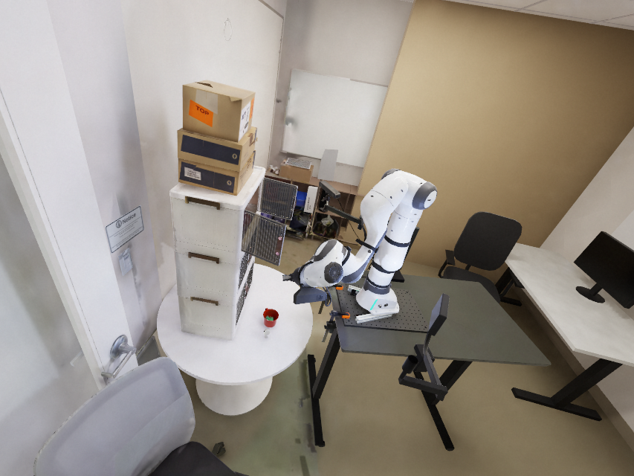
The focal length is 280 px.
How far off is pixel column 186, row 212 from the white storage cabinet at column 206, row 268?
approx 282 mm
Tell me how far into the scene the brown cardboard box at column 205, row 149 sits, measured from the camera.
About 1005 mm from the camera.
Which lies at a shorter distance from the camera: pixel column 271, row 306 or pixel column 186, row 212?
Pixel column 186, row 212, it seems.
